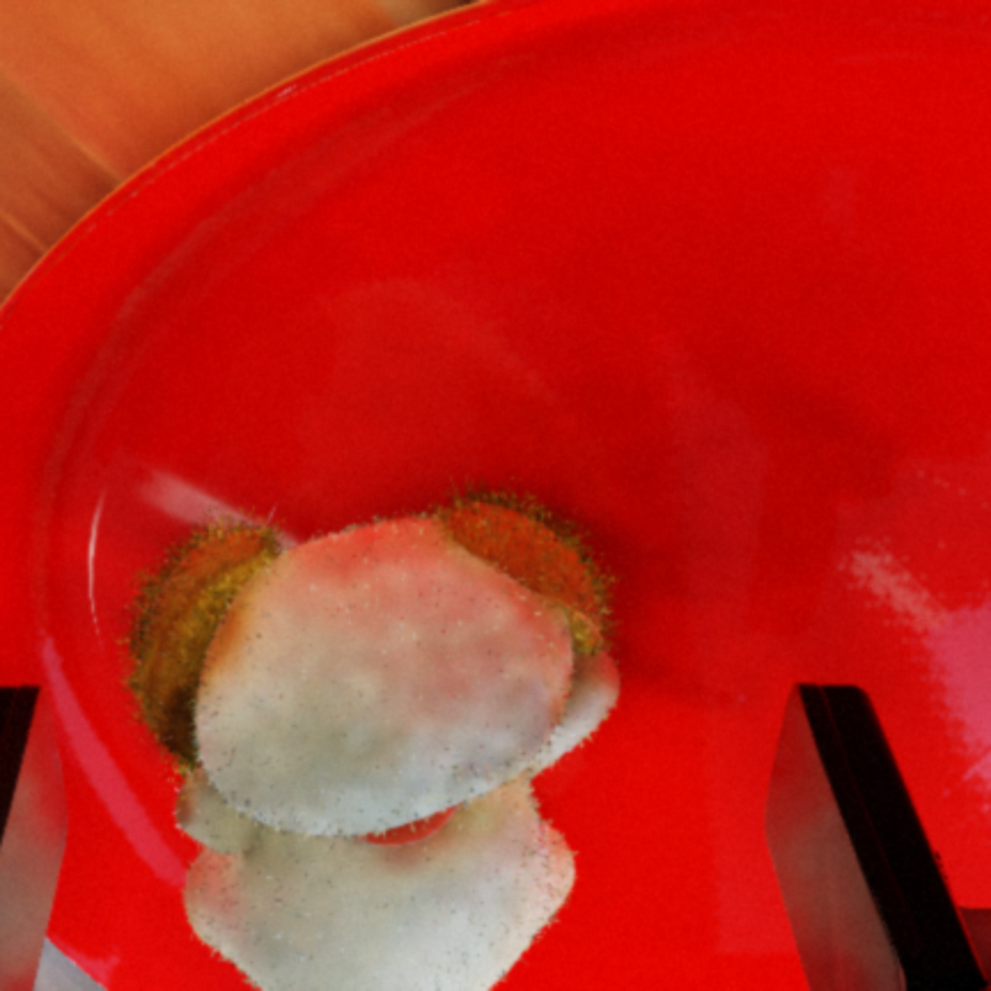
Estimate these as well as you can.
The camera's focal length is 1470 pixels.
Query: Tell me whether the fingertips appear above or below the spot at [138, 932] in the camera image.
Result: Above
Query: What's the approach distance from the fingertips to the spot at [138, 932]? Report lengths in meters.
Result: 0.010 meters
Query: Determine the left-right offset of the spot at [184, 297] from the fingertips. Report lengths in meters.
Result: Left 0.022 meters
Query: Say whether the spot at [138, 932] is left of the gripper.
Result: Yes
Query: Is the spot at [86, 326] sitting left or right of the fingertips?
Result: Left
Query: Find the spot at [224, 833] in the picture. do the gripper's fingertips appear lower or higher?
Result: Higher
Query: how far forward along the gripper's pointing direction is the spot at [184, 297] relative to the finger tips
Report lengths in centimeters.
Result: 0.9 centimeters
